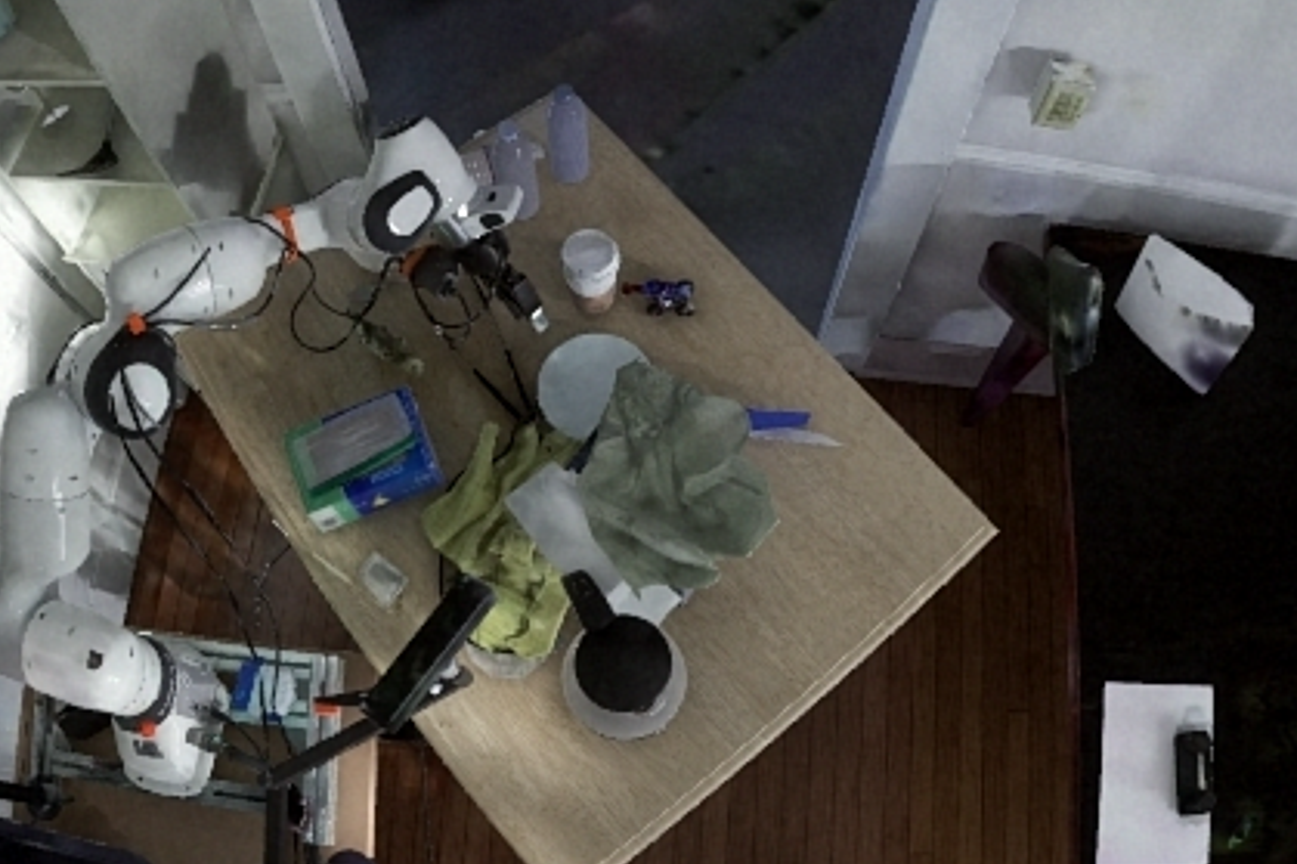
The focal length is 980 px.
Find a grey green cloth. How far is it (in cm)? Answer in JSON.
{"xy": [642, 515], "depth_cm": 109.4}
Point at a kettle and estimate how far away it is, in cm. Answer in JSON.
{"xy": [611, 670], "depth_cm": 104.0}
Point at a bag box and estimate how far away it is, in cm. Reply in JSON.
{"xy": [345, 450], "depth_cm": 124.5}
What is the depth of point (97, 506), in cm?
187.5
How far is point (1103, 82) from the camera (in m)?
1.474
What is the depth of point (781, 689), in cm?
125.5
